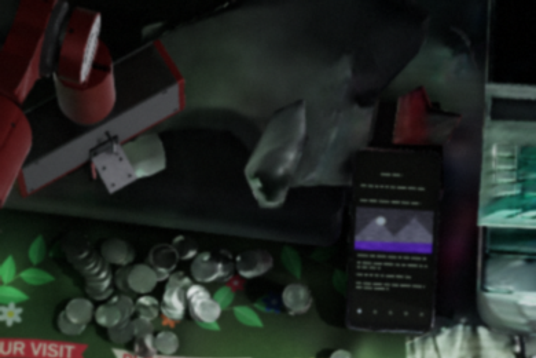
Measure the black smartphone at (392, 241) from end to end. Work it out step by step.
Real size ~ 16.3 cm
Edges: (388, 331), (397, 148)
Size in the image = sqrt((397 - 388)**2 + (331 - 148)**2) = 183 px
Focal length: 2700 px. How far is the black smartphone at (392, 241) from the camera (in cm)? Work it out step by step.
Distance from the camera = focal length * real size / size in the image = 2700 * 16.3 / 183 = 240.5 cm
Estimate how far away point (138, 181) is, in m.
2.398
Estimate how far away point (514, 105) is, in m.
2.277
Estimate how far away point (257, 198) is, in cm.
233.1
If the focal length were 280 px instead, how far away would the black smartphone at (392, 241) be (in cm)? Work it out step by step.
Distance from the camera = focal length * real size / size in the image = 280 * 16.3 / 183 = 24.9 cm
